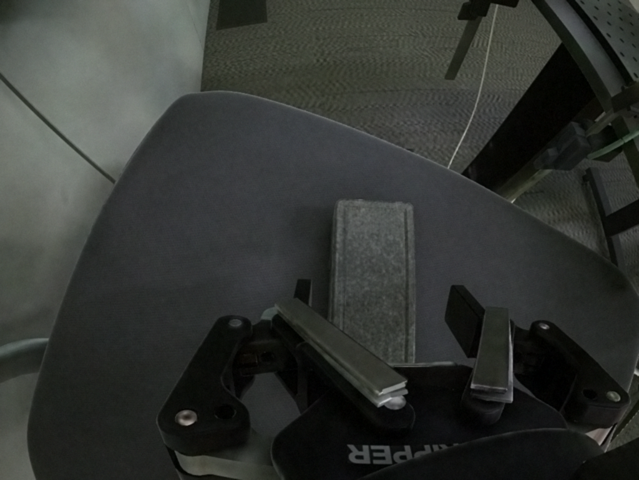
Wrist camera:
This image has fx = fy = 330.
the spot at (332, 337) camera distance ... 0.095 meters
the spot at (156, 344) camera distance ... 0.194 meters
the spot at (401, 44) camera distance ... 1.259 meters
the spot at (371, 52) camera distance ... 1.237 meters
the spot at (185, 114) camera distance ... 0.238 meters
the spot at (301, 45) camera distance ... 1.245 meters
